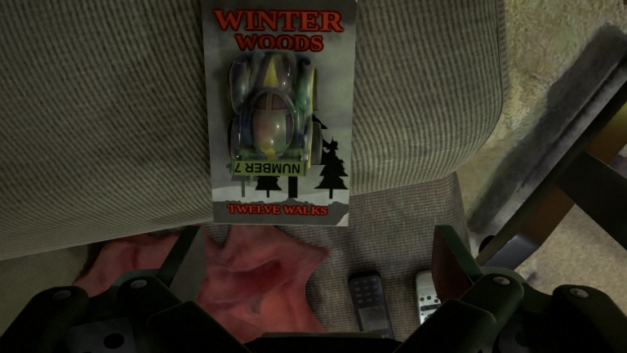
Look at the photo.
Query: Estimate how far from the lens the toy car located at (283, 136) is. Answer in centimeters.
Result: Approx. 29.0 cm
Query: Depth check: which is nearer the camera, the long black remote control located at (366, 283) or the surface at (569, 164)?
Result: The long black remote control located at (366, 283)
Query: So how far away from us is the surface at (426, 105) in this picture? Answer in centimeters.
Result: Approx. 36.0 cm
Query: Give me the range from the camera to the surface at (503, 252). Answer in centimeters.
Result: Approx. 104.9 cm
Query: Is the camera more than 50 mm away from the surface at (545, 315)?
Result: Yes
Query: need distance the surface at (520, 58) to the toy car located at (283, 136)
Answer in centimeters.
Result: Approx. 87.6 cm
